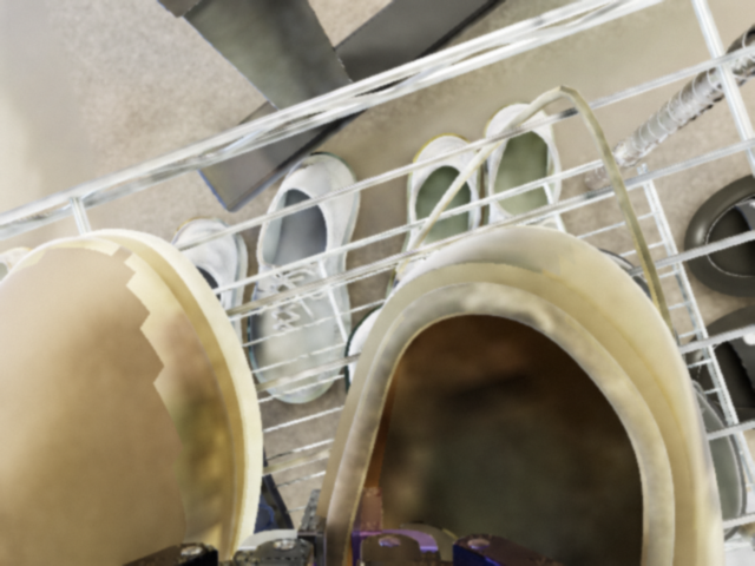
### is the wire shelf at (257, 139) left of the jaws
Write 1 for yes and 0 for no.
1

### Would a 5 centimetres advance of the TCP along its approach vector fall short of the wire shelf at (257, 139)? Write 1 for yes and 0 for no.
1

